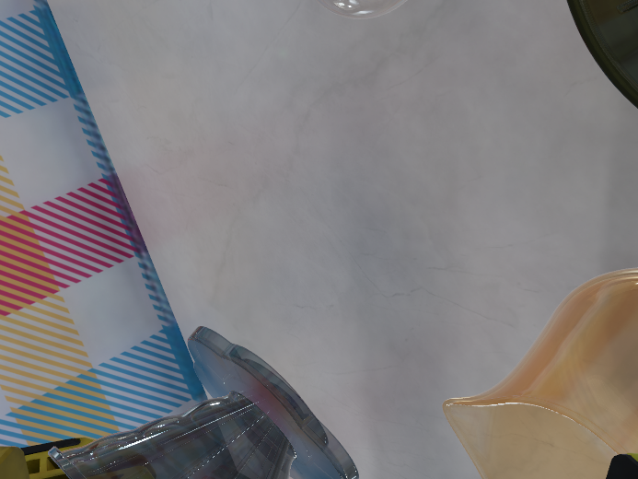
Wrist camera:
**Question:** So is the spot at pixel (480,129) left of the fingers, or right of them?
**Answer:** I'm going with right.

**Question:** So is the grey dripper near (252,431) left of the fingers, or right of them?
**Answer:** I'm going with left.

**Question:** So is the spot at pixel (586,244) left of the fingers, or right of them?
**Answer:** I'm going with right.

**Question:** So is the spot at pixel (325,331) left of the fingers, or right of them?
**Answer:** I'm going with right.

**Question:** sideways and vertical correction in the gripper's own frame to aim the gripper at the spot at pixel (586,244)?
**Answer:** The sideways and vertical offset from the gripper's axis to the spot at pixel (586,244) is 12.0 centimetres to the right and 8.2 centimetres down.

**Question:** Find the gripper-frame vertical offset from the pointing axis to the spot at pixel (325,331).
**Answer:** The gripper's vertical error to the spot at pixel (325,331), expressed in its own frame, is 23.4 centimetres down.

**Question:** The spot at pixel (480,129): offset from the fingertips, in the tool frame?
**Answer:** In the end effector's own frame, reaching the spot at pixel (480,129) takes a move of 8.0 centimetres to the right, 4.8 centimetres down and 24.2 centimetres forward.

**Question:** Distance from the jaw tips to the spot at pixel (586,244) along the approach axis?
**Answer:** Roughly 19.9 centimetres ahead of the tips.

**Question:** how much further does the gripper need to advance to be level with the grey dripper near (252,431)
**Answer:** 14.6 centimetres in the pointing direction.

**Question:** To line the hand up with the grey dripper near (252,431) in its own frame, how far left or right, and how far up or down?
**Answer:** It's 1.8 centimetres to the left and 13.6 centimetres down in the gripper's frame.

